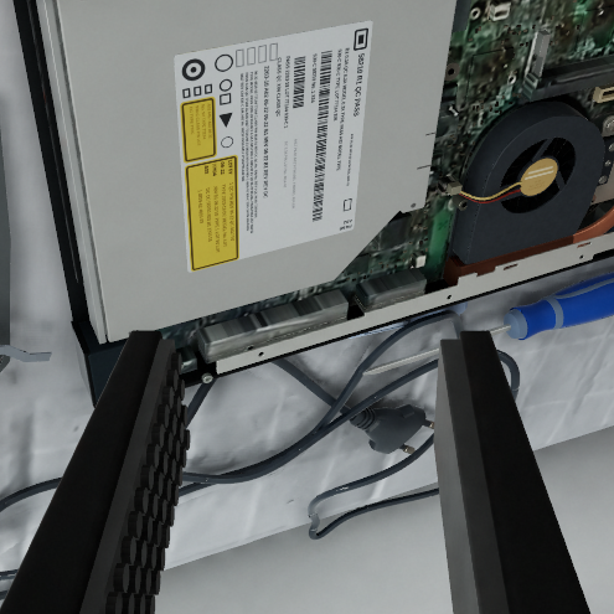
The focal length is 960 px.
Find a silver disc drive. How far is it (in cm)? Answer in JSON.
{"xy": [210, 166], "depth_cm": 30.7}
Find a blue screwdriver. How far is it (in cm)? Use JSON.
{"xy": [582, 302], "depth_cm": 47.0}
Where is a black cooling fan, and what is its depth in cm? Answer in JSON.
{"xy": [565, 163], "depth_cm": 38.9}
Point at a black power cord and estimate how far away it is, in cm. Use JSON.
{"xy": [400, 428], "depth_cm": 47.8}
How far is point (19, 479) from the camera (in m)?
0.395
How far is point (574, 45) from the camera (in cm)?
36.3
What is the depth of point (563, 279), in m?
0.479
